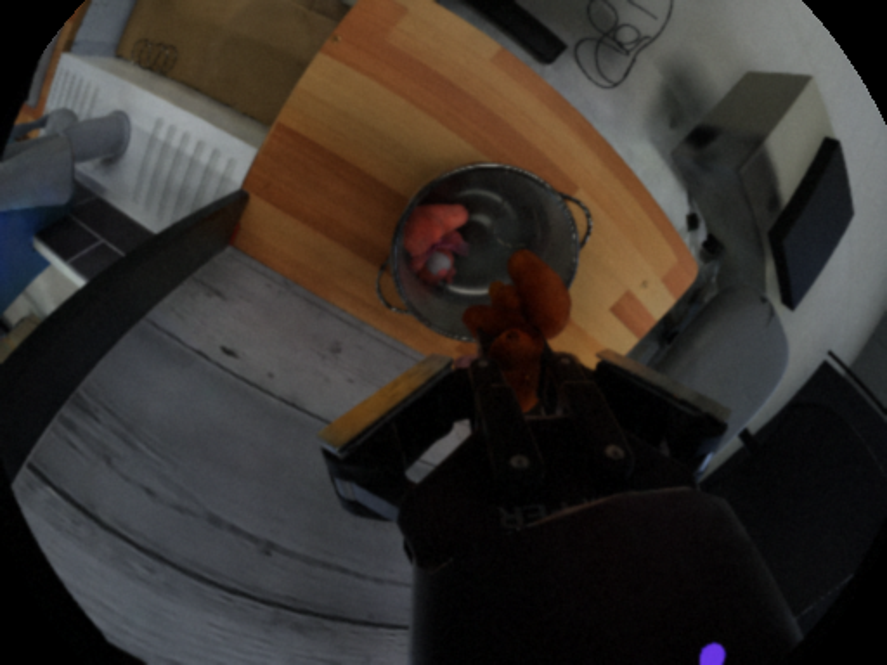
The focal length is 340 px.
The pink plush bunny toy at (439, 222): still ahead of the fingertips after they advance 100 millimetres in the direction they face?
Answer:
no
what move, relative to the hand itself, reaches the gray jointed tube at (113, 146)
In mm, please. Use signs: + is left and down and forward.
Answer:
(+319, -158, +47)
Vertical misalignment, gripper frame, to the pink plush bunny toy at (439, 222): how much and which way in mm? Use signs: + is down.
Answer:
-54
How far should the hand move laterally to line up with the pink plush bunny toy at (439, 222) in mm? Positive means left.
Answer:
+37
